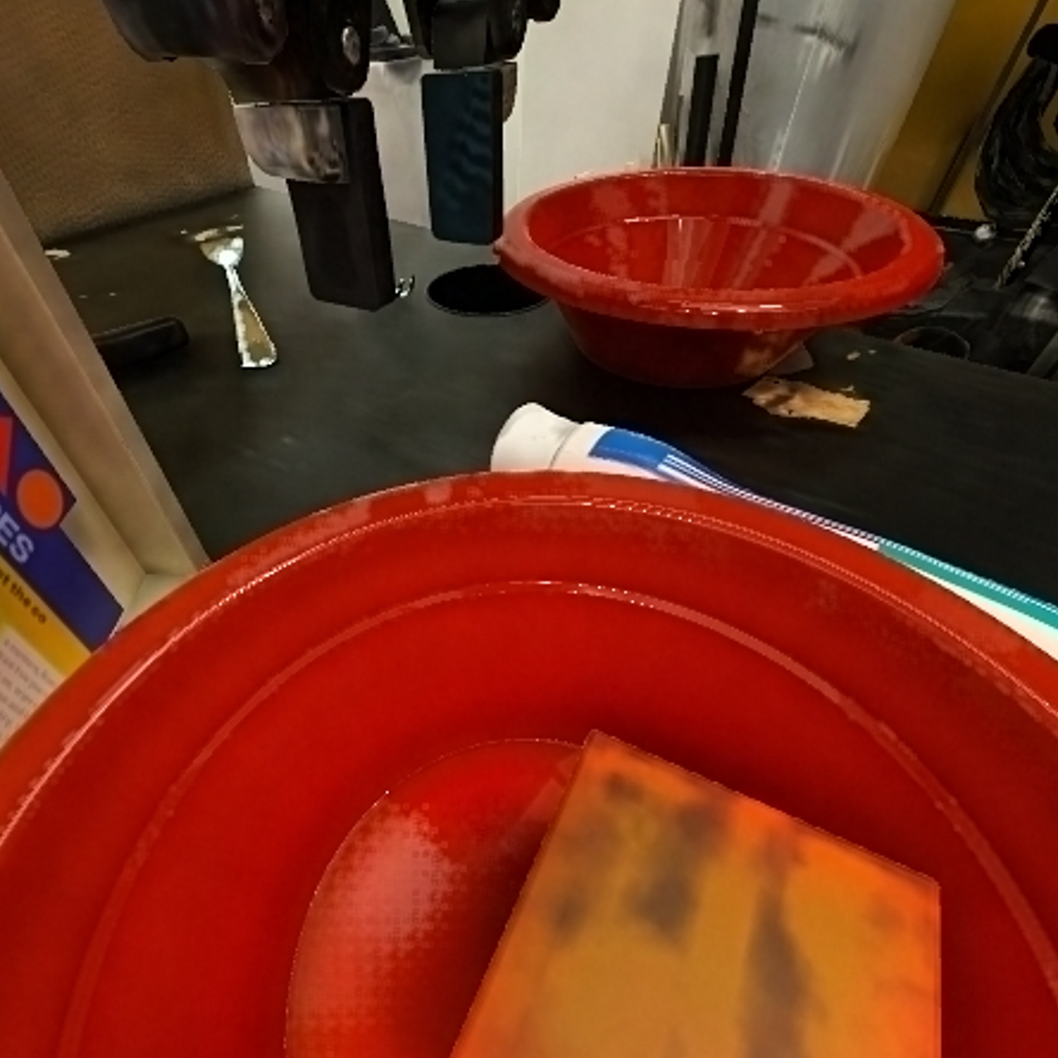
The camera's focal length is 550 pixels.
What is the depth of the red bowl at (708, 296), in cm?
18.8
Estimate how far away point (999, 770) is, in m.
0.083
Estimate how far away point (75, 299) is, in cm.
33.6
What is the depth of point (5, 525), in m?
0.117
